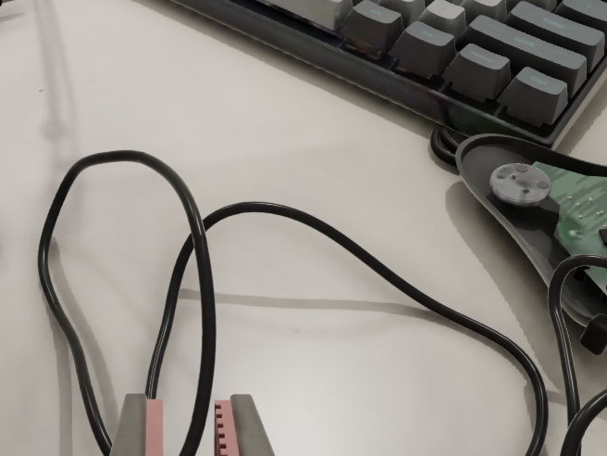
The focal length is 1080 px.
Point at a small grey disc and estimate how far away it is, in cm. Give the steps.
Pixel: (526, 192)
Endpoints: (489, 185), (551, 185)
Size in the image = 551 − 489 = 62 px
Physical size ≈ 2.1 cm
Distance from the camera = focal length × physical size ÷ size in the image = 1080 × 2.1 ÷ 62 = 36.6 cm
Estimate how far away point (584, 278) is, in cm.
35.7
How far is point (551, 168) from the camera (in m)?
0.394
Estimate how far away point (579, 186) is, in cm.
38.5
